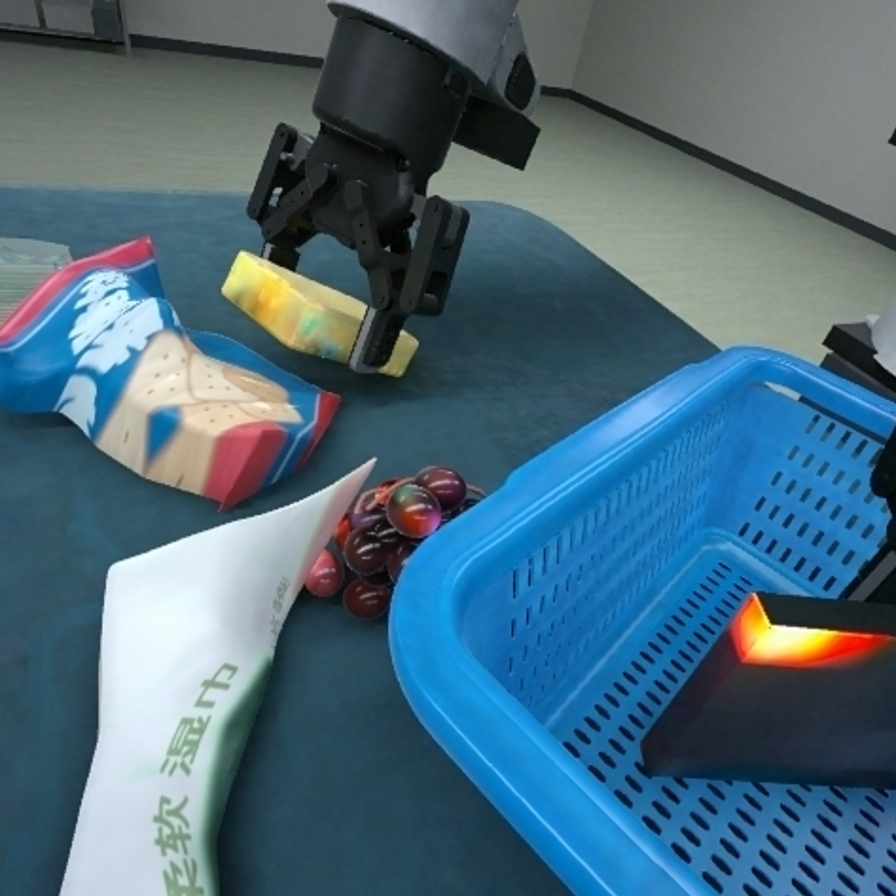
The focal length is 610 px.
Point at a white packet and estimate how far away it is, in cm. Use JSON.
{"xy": [237, 593], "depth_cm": 22.3}
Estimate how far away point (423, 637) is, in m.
0.142
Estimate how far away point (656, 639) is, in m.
0.276
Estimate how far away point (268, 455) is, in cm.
28.9
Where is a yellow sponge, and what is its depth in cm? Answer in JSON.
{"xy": [275, 305], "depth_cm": 31.9}
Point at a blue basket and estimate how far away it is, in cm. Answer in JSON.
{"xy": [679, 446], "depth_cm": 24.9}
